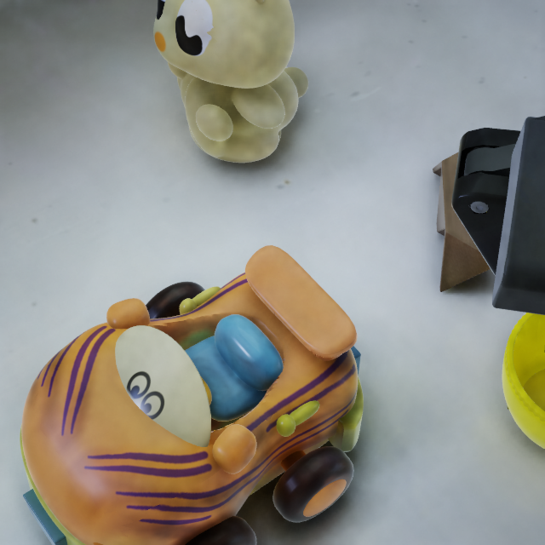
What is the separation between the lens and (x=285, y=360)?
0.43 meters

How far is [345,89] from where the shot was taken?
57.7 cm

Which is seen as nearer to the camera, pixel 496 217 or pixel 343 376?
pixel 496 217

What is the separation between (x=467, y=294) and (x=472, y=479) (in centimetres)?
8.2

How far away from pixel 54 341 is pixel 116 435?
0.319 feet

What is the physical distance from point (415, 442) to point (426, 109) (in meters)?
0.17

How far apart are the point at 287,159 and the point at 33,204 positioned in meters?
0.11

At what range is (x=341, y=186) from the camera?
545 mm

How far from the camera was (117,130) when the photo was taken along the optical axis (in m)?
0.56

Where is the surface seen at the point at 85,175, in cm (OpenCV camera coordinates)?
(-7.9, -4.1, 54.4)

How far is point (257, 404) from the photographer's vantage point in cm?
43.6

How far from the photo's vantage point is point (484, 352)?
0.50 metres

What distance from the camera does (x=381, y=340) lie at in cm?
50.2

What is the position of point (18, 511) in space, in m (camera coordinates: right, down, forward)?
(-0.090, 0.085, 0.456)

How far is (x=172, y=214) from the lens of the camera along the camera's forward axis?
0.53m

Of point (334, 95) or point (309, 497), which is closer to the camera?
point (309, 497)
